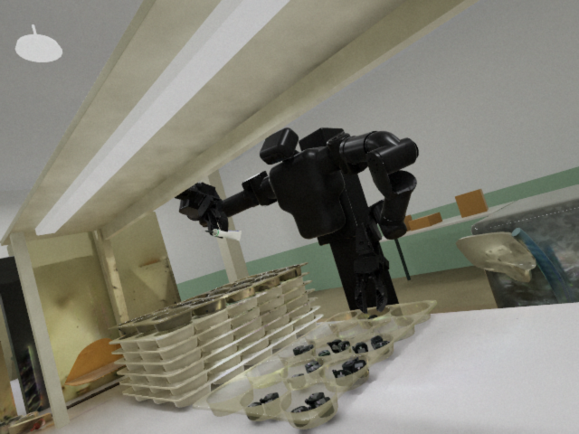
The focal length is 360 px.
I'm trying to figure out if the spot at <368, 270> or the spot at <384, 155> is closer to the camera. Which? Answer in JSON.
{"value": "spot at <384, 155>"}
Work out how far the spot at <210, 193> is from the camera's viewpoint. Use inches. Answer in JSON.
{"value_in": 52.9}
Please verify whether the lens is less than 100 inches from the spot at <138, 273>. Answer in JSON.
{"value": true}
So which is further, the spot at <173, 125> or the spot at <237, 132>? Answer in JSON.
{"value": "spot at <237, 132>"}
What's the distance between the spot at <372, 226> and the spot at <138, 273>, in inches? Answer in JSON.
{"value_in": 40.2}
